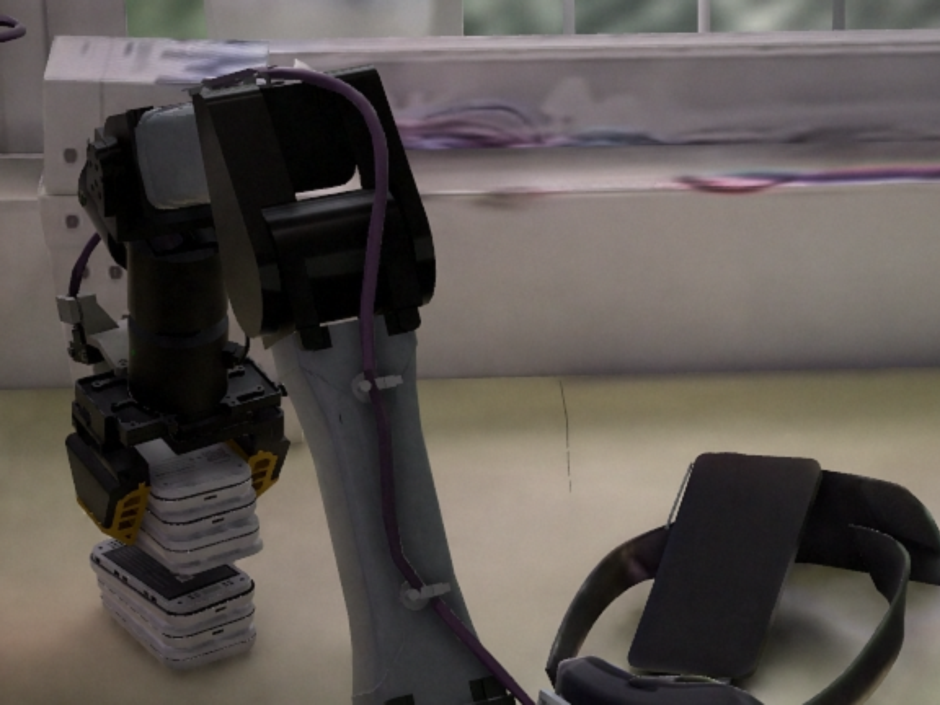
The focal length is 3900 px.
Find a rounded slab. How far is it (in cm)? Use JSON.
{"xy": [196, 511], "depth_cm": 222.1}
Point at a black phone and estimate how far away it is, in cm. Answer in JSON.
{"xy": [730, 629], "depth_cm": 225.2}
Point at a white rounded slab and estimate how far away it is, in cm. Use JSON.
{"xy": [214, 562], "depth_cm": 223.6}
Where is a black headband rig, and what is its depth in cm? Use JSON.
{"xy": [851, 536], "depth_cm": 234.0}
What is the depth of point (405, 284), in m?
1.899
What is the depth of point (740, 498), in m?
2.314
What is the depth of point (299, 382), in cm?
189.7
